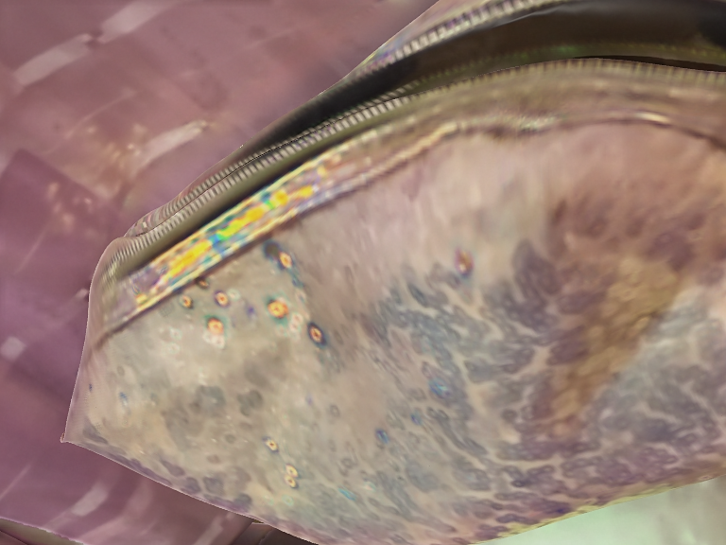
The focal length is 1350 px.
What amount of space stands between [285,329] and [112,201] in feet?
0.299

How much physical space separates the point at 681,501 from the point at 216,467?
0.111 m

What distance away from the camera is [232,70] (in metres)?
0.329

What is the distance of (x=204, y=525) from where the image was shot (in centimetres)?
44.2

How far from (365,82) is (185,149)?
11.6 cm

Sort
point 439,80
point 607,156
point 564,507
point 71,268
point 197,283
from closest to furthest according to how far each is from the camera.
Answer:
point 607,156 < point 439,80 < point 564,507 < point 197,283 < point 71,268

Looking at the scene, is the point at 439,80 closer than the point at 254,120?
Yes

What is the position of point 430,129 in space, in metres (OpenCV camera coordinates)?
(0.013, -0.027, 0.251)

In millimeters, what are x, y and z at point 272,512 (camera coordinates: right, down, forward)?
(-22, 59, 332)

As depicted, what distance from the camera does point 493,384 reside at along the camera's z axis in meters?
0.253

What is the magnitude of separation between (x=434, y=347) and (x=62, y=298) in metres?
0.161

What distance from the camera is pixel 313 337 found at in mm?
299

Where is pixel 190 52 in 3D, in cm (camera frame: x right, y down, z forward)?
(-4.2, -5.3, 32.7)

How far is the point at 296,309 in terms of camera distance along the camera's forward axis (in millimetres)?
300

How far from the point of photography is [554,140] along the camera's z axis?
0.757ft

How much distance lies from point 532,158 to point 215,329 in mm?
108

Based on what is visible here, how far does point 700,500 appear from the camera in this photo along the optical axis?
1.032 feet

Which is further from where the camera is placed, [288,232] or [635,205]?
[288,232]

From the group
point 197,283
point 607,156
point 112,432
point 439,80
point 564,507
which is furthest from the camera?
point 112,432

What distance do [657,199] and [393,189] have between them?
5.0cm

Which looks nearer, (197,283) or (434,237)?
(434,237)

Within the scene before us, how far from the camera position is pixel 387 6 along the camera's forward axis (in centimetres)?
29.5

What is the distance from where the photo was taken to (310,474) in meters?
0.315
